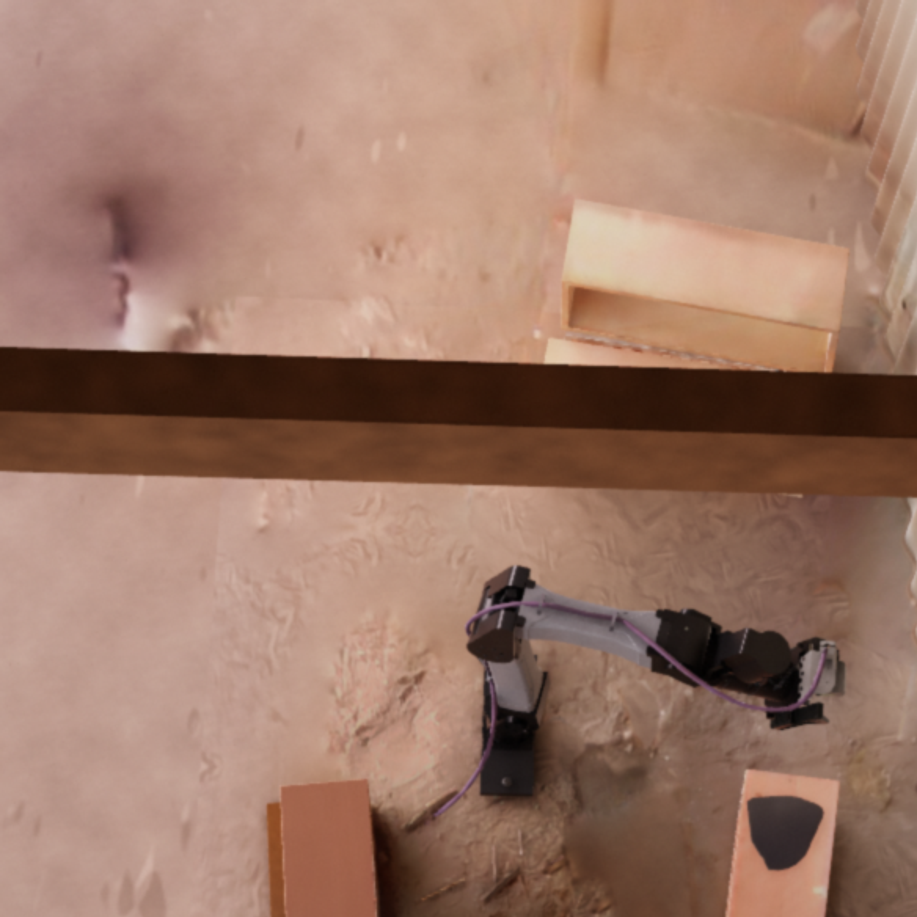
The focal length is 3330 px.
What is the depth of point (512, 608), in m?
4.279
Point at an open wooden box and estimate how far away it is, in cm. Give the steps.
Pixel: (798, 286)
Edge pixels: (564, 263), (841, 313)
Size in pixels = √((841 − 564)² + (313 − 263)²) = 281 px
Physical size ≈ 39.5 cm
Depth = focal length × physical size / size in pixels = 3330 × 39.5 / 281 = 468.1 cm
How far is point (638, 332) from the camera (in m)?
4.789
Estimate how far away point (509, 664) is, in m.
4.399
